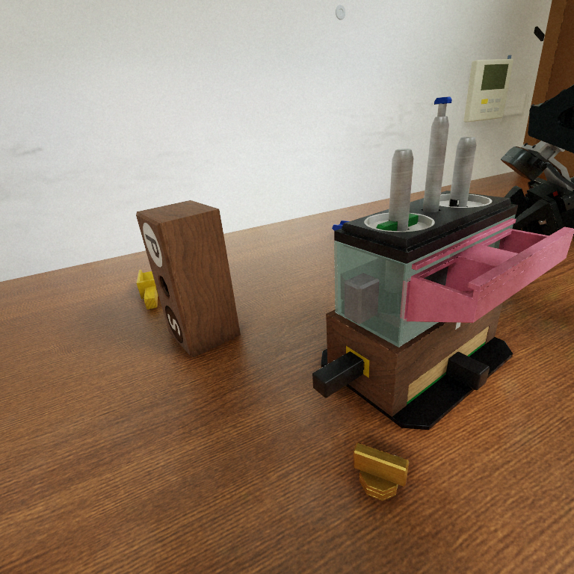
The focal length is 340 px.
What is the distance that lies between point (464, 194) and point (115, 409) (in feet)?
0.989

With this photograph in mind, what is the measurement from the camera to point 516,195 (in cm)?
48.3

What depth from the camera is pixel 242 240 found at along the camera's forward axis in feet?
1.954

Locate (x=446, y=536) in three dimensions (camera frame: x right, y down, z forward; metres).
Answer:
(0.078, 0.122, 0.166)

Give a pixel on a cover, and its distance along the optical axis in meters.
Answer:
[207, 314], 0.302 meters

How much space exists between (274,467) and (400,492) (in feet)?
0.237

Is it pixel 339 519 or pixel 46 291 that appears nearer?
pixel 339 519

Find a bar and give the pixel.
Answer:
[339,367]

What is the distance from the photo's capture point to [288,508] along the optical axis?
0.184m

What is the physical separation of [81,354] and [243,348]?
0.158 metres

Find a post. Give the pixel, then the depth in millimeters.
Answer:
[433, 177], 217 millimeters

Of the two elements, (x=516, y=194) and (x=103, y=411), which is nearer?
(x=103, y=411)

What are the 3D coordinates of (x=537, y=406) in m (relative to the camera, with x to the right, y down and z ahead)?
(0.170, 0.081, 0.231)

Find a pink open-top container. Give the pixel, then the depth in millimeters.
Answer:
(471, 272), 207 millimeters

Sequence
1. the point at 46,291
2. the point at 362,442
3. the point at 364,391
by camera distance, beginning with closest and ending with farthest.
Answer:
1. the point at 362,442
2. the point at 364,391
3. the point at 46,291

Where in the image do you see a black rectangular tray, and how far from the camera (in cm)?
[394,245], 19.1 cm

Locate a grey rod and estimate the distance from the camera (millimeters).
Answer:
[459, 184], 237 millimeters

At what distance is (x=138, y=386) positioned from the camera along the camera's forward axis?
0.281 m

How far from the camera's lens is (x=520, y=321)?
0.318m

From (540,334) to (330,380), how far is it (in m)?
0.213

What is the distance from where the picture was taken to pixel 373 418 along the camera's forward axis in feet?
0.763

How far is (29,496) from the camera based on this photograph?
20.2cm

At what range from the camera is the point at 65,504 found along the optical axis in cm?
19.6
